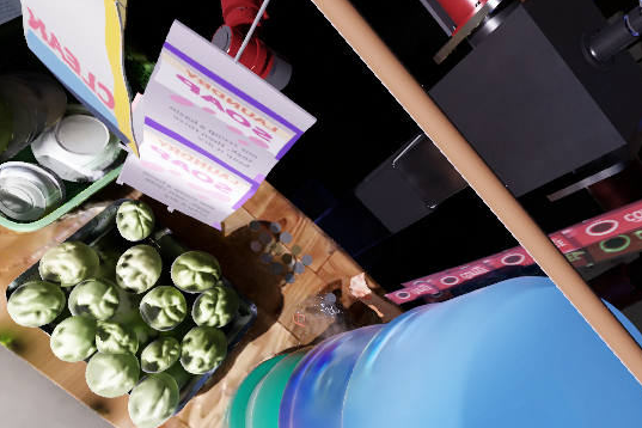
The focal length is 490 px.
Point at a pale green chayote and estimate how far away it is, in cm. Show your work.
Pixel: (203, 349)
Endpoints: (203, 325), (203, 374)
Apparent span = 374 − 325 = 49 px
True span ≈ 8.3 cm
Distance from the camera = focal length × true span / apparent span = 490 × 8.3 / 49 = 83.0 cm
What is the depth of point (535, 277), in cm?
42.1
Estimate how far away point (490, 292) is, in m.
0.397
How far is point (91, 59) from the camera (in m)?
0.386
